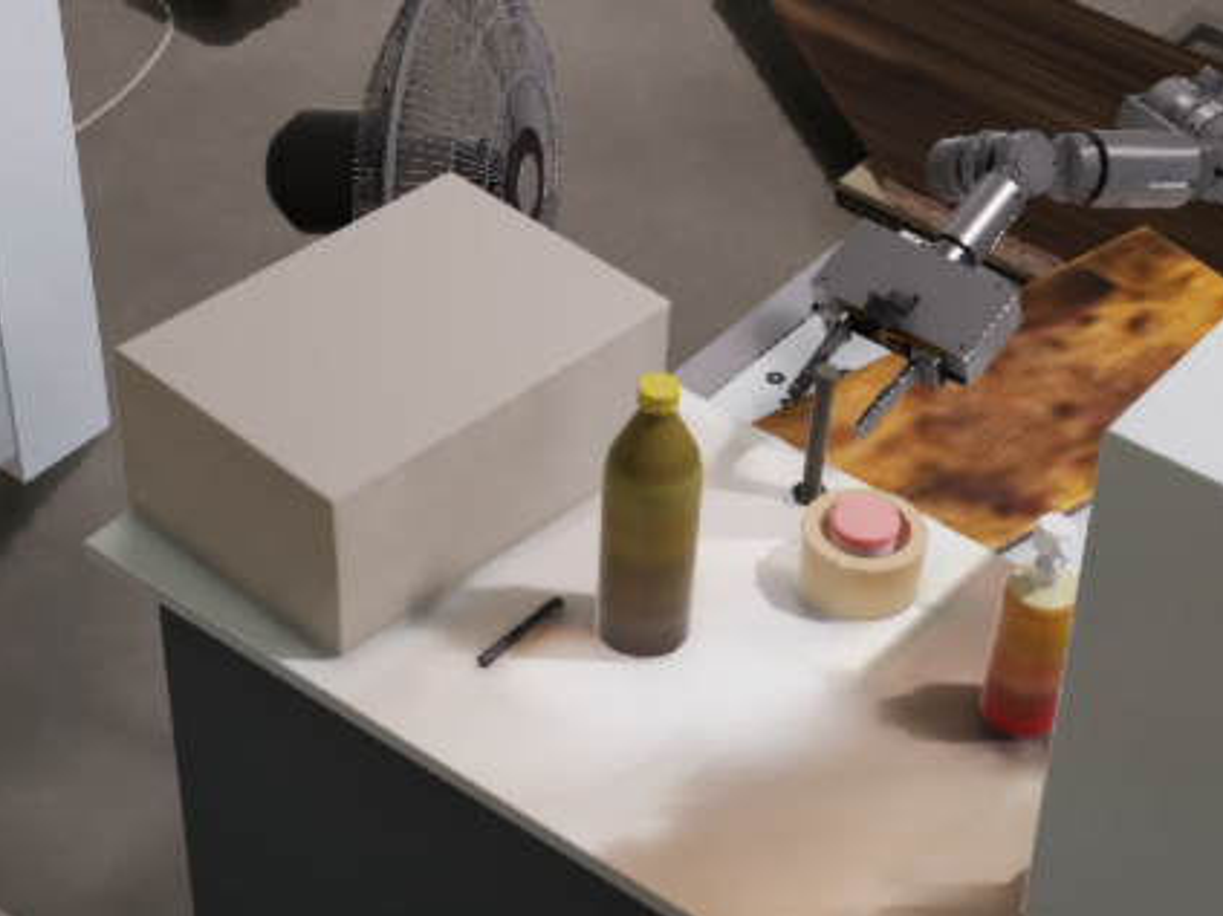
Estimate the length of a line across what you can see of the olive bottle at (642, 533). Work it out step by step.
True size ≈ 8.0 cm
Edges: (599, 531), (699, 536)
Size in pixels = √((699 − 599)² + (536 − 531)²) = 100 px
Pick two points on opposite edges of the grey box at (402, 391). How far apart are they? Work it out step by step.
True size ≈ 43.6 cm
Edges: (173, 538), (604, 262)
Size in pixels = √((604 − 173)² + (538 − 262)²) = 512 px
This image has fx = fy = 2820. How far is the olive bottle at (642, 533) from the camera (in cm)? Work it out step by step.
Depth = focal length × true size / size in pixels = 2820 × 8.0 / 100 = 225.6 cm
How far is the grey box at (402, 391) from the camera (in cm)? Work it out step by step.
Depth = focal length × true size / size in pixels = 2820 × 43.6 / 512 = 240.1 cm
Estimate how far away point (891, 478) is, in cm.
265.2
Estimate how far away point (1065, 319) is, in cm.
283.3
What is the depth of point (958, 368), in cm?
241.1
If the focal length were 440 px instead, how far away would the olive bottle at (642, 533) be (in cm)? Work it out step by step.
Depth = focal length × true size / size in pixels = 440 × 8.0 / 100 = 35.2 cm
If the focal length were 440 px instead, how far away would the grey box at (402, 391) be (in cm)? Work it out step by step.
Depth = focal length × true size / size in pixels = 440 × 43.6 / 512 = 37.5 cm
